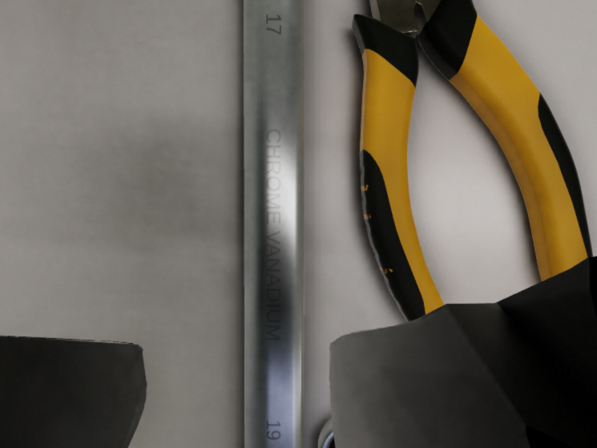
The large silver wrench at (282,326) has a depth from the camera of 12.6 cm.
Looking through the camera, the yellow handled pliers at (537,127) is about 12.0 cm away.
As the crow flies, the surface at (578,65) to the large silver wrench at (282,326) is 11.8 cm.
